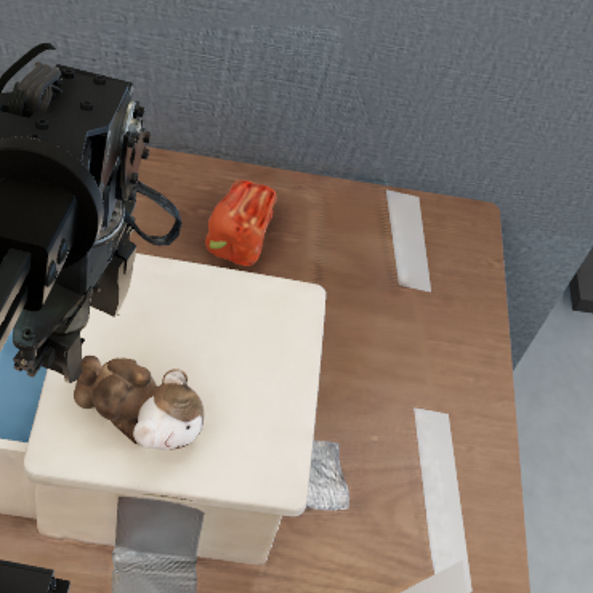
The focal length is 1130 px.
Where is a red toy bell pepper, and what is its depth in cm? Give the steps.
Location: (233, 221)
Edge pixels: (227, 259), (251, 182)
Size in pixels = √((251 − 227)² + (259 − 182)²) = 81 px
True size ≈ 6.0 cm
Depth = focal length × true size ÷ size in pixels = 1130 × 6.0 ÷ 81 = 83.7 cm
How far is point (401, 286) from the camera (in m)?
0.837
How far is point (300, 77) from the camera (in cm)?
80.3
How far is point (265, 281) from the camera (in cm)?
68.4
